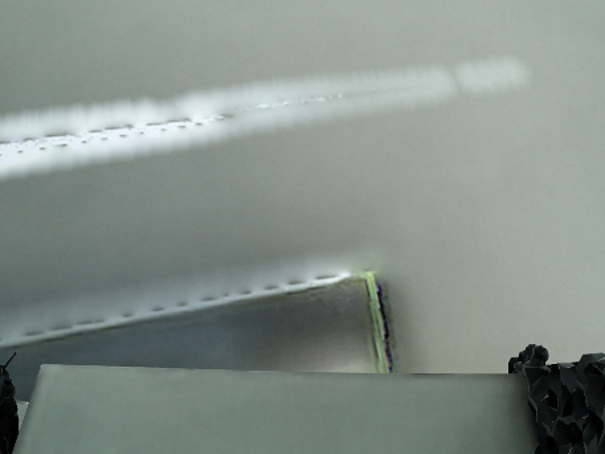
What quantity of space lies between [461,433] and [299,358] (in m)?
0.08

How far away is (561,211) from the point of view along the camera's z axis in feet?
0.60

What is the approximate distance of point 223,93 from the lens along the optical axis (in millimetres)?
189

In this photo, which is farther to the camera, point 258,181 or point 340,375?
point 258,181

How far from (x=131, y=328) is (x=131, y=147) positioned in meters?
0.05

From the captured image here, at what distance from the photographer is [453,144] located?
0.19 metres

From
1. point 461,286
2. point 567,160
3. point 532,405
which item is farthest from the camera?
point 567,160

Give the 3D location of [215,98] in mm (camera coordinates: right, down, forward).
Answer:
(-24, -35, 187)

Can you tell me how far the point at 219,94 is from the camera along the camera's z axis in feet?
0.62

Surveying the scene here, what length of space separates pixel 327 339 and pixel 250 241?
0.03 meters

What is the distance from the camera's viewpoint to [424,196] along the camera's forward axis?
7.15 inches

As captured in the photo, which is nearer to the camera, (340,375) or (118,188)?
(340,375)

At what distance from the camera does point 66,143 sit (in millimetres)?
176

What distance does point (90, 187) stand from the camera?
17.1cm

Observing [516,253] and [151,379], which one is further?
[516,253]

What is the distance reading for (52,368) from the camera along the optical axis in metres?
0.09

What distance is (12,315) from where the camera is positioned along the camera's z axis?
0.15 meters

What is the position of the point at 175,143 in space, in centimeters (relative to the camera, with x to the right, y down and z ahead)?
(-3.3, -2.2, 18.0)

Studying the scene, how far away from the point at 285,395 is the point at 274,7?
5.86 inches

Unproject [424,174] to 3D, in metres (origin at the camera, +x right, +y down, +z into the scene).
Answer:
(0.033, -0.014, 0.185)

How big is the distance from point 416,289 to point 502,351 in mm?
25

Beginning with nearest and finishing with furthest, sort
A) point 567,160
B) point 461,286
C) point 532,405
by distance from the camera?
point 532,405 < point 461,286 < point 567,160

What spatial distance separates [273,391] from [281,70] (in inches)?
5.02
